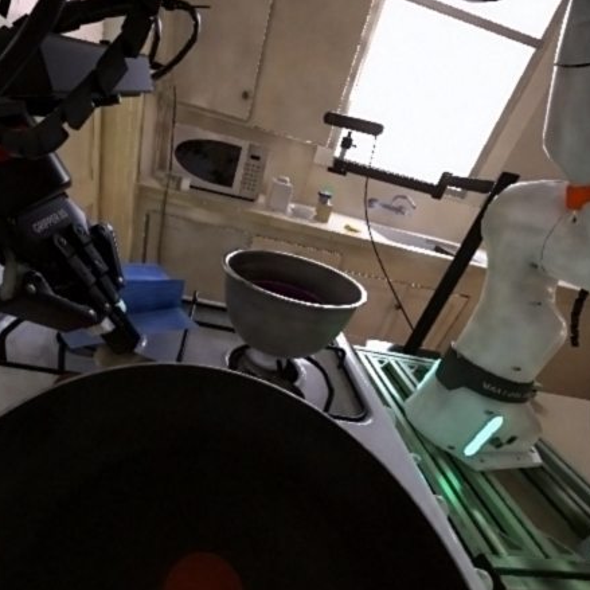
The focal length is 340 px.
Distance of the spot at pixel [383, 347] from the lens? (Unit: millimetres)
approx. 915 mm

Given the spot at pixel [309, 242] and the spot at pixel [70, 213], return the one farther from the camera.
the spot at pixel [309, 242]

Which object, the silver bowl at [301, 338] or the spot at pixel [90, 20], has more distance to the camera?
the silver bowl at [301, 338]

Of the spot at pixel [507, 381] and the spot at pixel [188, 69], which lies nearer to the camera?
the spot at pixel [507, 381]

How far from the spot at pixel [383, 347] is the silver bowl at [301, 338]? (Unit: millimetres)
approx. 595 mm

